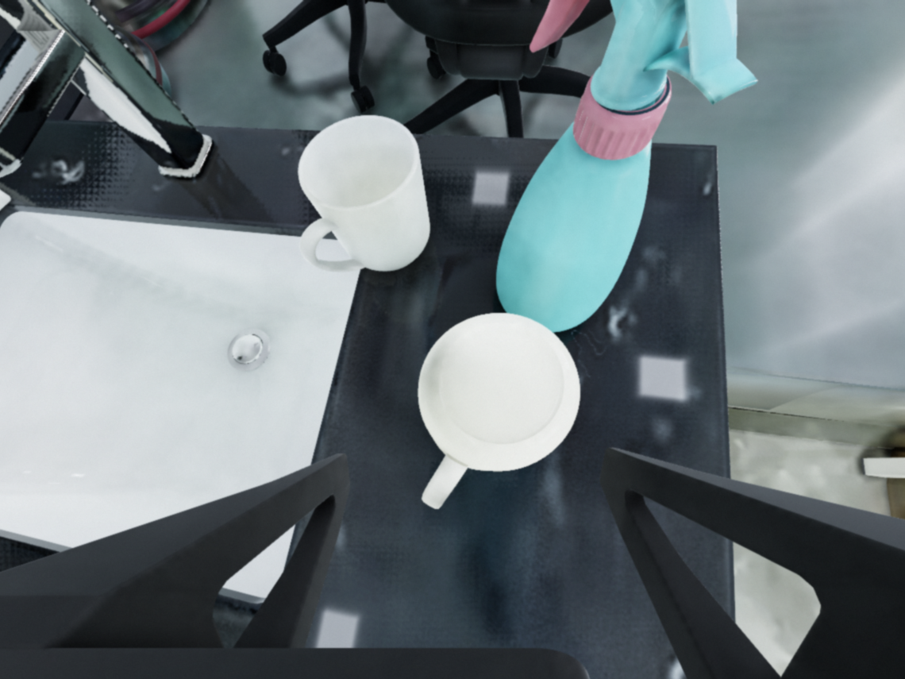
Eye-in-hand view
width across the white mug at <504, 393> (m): 0.074
